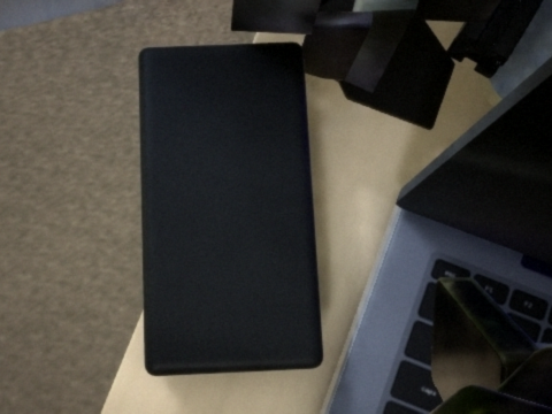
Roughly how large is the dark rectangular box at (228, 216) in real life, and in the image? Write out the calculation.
Physical span ≈ 14.3 cm
Endpoints: (222, 43), (234, 372)
Span in pixels = √((234 - 222)² + (372 - 43)²) = 329 px
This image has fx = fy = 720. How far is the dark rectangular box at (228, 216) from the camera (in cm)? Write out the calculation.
Distance = focal length × physical span / span in pixels = 720 × 14.3 / 329 = 31.3 cm
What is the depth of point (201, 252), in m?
0.304
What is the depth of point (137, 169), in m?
1.113
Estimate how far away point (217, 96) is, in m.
0.317
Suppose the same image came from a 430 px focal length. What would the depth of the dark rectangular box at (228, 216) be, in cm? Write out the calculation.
Distance = focal length × physical span / span in pixels = 430 × 14.3 / 329 = 18.7 cm
